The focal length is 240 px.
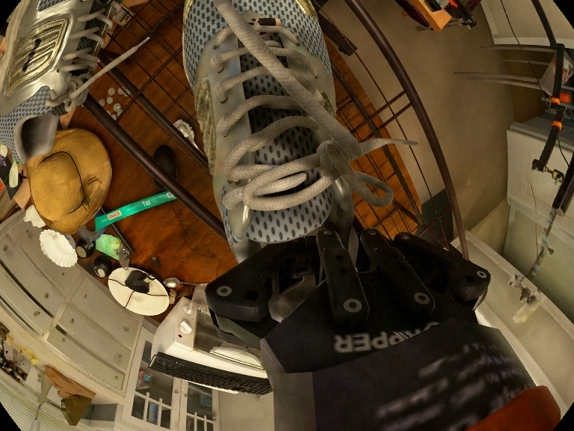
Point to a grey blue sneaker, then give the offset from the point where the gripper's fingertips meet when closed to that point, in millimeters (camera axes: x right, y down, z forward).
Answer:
[259,163], offset (-45, -25, -74)

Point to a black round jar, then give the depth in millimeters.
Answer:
(102,262), 541 millimeters

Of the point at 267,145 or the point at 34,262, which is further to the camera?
the point at 34,262

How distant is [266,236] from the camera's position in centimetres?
9.6

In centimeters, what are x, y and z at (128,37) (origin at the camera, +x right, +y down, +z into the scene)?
(-37.1, -41.5, 34.9)

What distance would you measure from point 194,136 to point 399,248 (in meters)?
0.51

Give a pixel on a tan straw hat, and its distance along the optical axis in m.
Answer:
(67, 200), 0.381 m

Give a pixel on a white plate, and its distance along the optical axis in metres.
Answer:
(148, 304), 0.686 metres

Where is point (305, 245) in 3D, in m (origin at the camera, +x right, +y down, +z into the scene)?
(0.009, 0.015, 0.118)

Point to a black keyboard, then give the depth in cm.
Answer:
(208, 373), 57.6 cm

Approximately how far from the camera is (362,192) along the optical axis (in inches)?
3.39

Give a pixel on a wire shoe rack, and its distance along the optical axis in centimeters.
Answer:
(374, 34), 19.3 centimeters

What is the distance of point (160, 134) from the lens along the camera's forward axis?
1.568 ft

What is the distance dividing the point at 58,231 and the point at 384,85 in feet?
5.66

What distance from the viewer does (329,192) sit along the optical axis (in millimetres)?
115

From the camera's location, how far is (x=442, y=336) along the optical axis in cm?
3.6

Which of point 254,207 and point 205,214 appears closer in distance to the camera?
point 254,207

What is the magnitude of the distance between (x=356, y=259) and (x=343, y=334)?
0.222 feet

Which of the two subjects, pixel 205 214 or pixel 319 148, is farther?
pixel 205 214

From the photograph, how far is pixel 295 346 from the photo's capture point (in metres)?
0.06

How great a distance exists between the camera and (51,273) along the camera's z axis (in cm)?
101.8

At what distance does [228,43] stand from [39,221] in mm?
864

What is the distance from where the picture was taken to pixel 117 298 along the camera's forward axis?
2.068 ft
